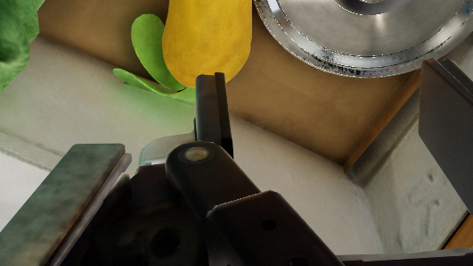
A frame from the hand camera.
Is the pointing axis of your fingers within 2 in of pixel (x=250, y=144)? -> No.
How far in the gripper's pointing direction does pixel (x=250, y=144) lie beyond the fingertips? -> Approx. 5 in.
In this camera frame, is pixel (x=280, y=153) above or below where the gripper is pointing, i.e. should it move up or down? -> Down.
Ignoring left-right and up-down, how far ahead of the fingers along the gripper's pointing direction is pixel (x=280, y=153)? -> Approx. 5 in.
